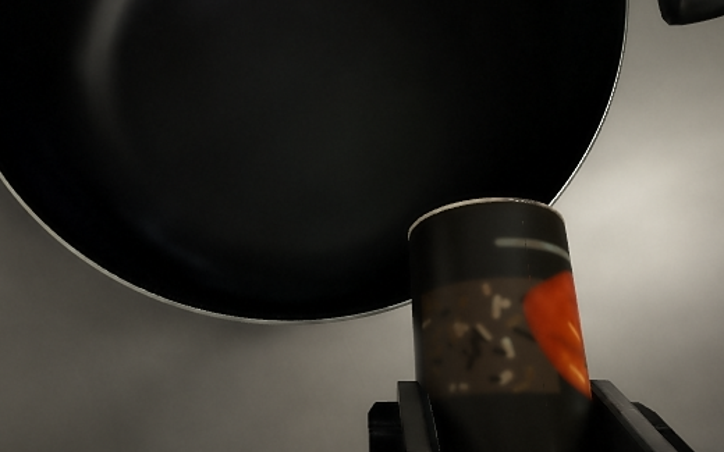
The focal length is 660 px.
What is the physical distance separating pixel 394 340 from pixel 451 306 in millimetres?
181

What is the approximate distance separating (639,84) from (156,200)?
25.6cm

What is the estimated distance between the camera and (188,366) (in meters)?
0.318

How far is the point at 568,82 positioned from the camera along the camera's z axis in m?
0.285

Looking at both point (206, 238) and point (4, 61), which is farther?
point (206, 238)

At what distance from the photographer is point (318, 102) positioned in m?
0.333

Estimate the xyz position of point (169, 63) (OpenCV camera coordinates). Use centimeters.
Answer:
(-9.8, -8.3, 33.0)

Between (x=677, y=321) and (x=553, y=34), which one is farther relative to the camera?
(x=677, y=321)

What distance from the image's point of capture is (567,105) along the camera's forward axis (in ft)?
0.920

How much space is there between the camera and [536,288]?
148 mm

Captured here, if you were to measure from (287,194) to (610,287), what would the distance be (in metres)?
0.170

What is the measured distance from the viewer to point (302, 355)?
0.322m

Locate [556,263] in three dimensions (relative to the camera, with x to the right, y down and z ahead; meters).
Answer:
(0.045, 0.009, 0.154)

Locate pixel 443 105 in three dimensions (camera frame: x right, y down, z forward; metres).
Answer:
(0.042, -0.062, 0.337)

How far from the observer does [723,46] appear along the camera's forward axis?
0.354 m

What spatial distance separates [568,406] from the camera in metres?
0.139

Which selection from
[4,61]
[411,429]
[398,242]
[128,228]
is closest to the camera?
[411,429]

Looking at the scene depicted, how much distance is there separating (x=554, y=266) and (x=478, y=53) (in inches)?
8.40

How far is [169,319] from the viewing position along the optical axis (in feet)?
1.049

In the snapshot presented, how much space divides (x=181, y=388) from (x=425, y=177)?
159mm

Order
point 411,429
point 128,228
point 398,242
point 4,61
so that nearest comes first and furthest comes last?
point 411,429 → point 4,61 → point 128,228 → point 398,242

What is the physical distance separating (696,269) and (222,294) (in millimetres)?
239

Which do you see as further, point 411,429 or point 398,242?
point 398,242
